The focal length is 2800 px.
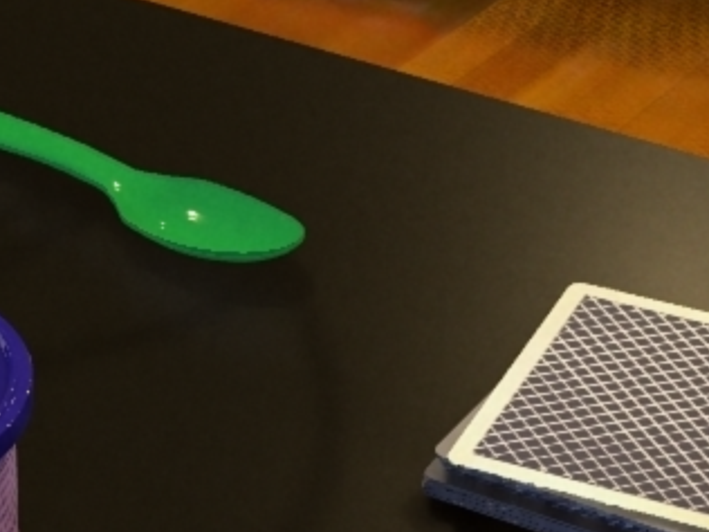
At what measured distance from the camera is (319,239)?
72.8 centimetres

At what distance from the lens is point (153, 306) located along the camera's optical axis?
69.3cm

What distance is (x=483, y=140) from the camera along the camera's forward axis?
78.4 centimetres

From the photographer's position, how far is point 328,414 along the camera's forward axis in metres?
0.65

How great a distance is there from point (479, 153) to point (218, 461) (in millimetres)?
176

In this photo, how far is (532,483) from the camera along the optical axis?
1.960 ft

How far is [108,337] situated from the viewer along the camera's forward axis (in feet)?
2.23

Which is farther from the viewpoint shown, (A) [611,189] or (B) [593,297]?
(A) [611,189]

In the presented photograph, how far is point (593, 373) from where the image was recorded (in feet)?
2.10

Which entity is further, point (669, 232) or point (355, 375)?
point (669, 232)

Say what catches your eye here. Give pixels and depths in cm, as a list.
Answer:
- cards (636, 384): 63.5 cm
- green spoon (198, 230): 72.4 cm

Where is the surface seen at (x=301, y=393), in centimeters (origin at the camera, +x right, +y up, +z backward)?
(-1.2, -3.0, -65.9)

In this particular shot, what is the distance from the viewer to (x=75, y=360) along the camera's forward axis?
66.8 centimetres

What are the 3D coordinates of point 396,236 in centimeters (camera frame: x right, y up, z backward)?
(1.1, 0.8, -73.1)

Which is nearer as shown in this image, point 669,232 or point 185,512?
point 185,512

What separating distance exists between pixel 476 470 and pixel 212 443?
0.227ft

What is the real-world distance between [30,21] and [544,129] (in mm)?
164

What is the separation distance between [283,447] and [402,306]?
74 mm
